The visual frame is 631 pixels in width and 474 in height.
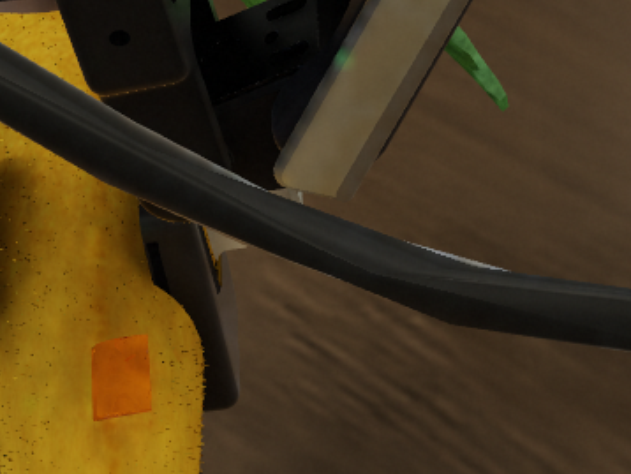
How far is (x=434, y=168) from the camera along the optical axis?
0.56 meters

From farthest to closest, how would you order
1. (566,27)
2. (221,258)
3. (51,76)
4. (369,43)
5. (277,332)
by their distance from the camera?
(566,27), (277,332), (221,258), (369,43), (51,76)

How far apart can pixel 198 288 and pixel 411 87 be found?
4.7 centimetres

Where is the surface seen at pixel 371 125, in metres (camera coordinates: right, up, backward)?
(0.007, 0.013, -0.415)

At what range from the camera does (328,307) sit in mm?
539

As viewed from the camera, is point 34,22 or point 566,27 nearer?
point 34,22

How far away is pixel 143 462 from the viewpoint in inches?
16.82

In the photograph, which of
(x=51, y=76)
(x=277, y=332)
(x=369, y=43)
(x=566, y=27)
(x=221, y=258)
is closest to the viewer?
(x=51, y=76)

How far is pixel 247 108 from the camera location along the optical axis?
0.42 metres

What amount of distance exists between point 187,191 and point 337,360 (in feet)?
0.89

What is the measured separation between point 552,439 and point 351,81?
0.12 m

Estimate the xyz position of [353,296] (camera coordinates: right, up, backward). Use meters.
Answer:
(0.006, -0.009, -0.540)

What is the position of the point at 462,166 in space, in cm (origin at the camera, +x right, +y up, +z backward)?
(2.3, 1.1, -55.7)

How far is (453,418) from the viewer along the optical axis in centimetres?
52.0

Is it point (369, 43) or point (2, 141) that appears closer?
point (369, 43)

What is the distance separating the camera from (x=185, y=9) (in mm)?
414

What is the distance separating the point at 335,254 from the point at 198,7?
0.561 feet

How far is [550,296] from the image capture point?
274 mm

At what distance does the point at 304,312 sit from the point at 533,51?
0.07 metres

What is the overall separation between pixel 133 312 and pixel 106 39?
4.8 centimetres

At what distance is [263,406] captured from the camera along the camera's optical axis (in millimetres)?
527

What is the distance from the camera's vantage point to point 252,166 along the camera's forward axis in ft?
1.41

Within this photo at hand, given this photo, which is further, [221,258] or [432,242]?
[432,242]
